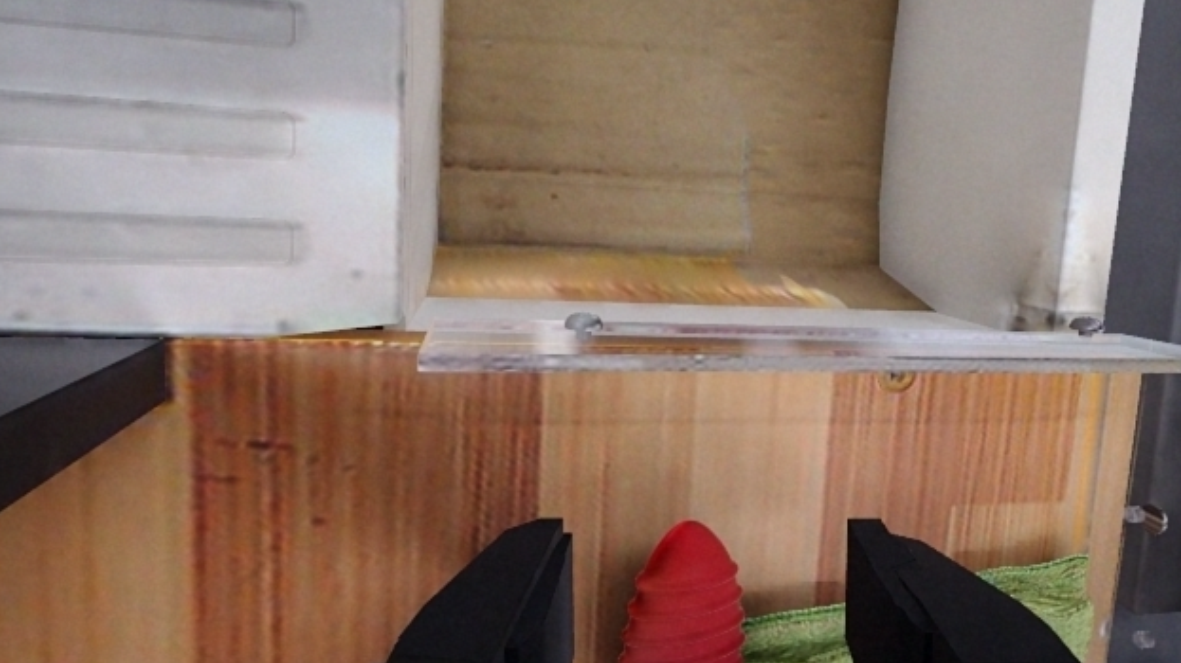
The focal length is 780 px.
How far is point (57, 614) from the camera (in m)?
0.133
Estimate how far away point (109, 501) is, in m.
0.132
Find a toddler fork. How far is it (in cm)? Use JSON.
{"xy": [698, 656], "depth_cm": 14.0}
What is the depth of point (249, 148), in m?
0.131
